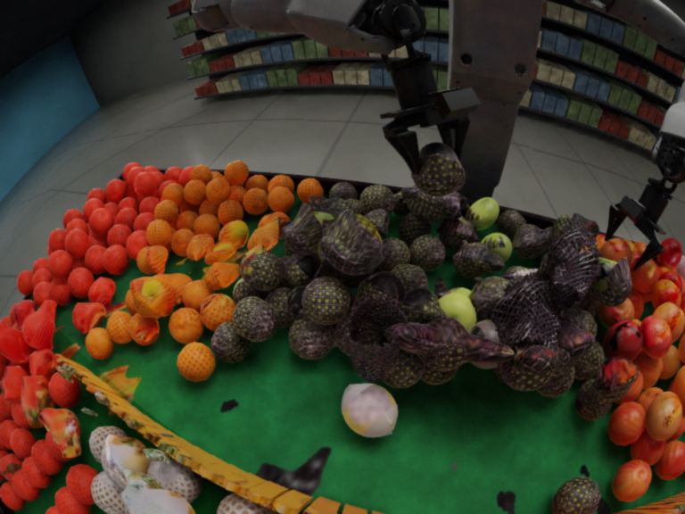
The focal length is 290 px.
Q1. Can you estimate how far the orange fruit at (224, 273) is from the netted fruit at (453, 340), in centimeters?
A1. 41.2

Q2. the depth at the spot at pixel (429, 221), in centimeters?
A2. 55.1

Q3. How far is the netted fruit at (453, 340) from me, looking through this camera, in centimeters?
A3. 32.9

Q4. Which is at a greater distance from the camera, the yellow picket fence divider at (214, 466) or the orange fruit at (224, 273)?
A4. orange fruit

